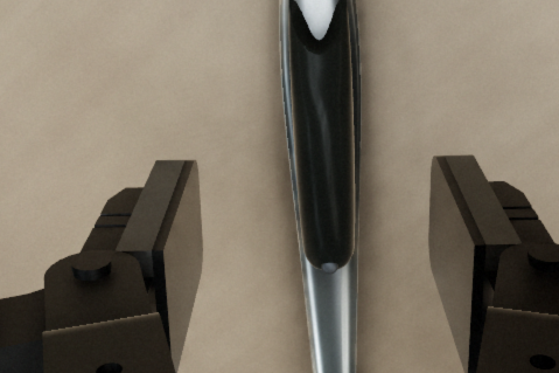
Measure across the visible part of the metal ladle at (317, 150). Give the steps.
Actual size ≈ 1.9 cm
Edges: (288, 152), (360, 148)
Size in the image = sqrt((360 - 288)^2 + (152 - 148)^2) = 72 px
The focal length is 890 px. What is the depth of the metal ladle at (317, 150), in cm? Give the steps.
Depth = focal length * actual size / size in the image = 890 * 1.9 / 72 = 23.5 cm
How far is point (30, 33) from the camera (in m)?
0.228
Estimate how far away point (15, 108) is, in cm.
23.4
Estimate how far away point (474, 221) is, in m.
0.129
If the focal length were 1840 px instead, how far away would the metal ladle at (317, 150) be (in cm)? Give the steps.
Depth = focal length * actual size / size in the image = 1840 * 1.9 / 72 = 48.6 cm
